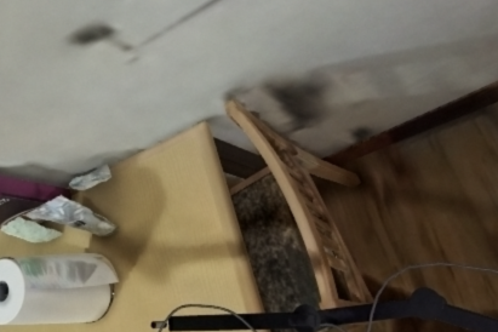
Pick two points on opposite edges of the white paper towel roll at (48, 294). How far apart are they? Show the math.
Real span ~ 14.6 cm
Endpoints: (47, 254), (50, 323)
Apparent span = sqrt((50 - 47)**2 + (323 - 254)**2) = 69 px
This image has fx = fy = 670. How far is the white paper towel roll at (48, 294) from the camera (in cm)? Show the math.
Distance from the camera = focal length * real span / apparent span = 670 * 14.6 / 69 = 141.8 cm
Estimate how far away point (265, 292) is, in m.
1.70
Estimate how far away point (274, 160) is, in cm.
131.9
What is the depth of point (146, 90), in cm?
138.9
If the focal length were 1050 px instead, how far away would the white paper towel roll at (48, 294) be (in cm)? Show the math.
Distance from the camera = focal length * real span / apparent span = 1050 * 14.6 / 69 = 222.2 cm
